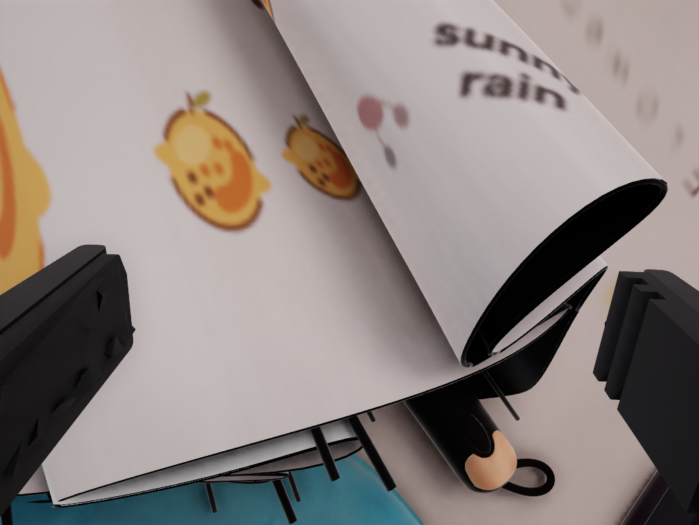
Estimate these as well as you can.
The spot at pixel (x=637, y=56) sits 33 centimetres from the camera.
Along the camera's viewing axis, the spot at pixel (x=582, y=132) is 9 centimetres out.
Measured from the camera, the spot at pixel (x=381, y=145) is 11 centimetres away.
